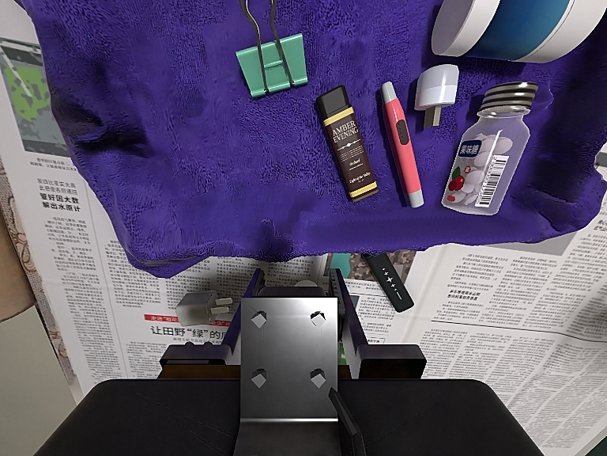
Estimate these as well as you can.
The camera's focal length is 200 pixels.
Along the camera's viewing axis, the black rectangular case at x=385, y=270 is 0.20 metres out.
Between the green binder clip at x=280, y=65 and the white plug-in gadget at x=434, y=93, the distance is 0.10 metres.
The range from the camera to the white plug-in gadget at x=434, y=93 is 0.13 metres.
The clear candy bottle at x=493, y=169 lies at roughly 0.14 metres from the camera.
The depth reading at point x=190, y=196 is 0.17 metres.
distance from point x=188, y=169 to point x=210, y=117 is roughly 0.05 metres
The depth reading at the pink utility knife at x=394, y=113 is 0.14 metres.
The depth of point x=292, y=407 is 0.06 metres.
